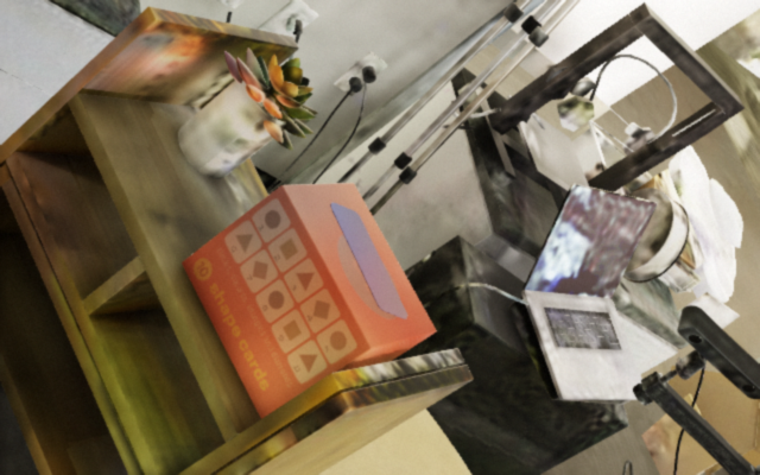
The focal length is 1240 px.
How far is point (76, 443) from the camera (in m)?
0.949
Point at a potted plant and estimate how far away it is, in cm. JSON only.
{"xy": [267, 95], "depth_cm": 93.4}
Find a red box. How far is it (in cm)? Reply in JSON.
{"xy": [296, 282], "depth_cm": 83.0}
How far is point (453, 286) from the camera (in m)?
2.410
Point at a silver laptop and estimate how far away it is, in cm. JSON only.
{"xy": [553, 286], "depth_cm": 249.1}
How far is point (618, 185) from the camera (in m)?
2.840
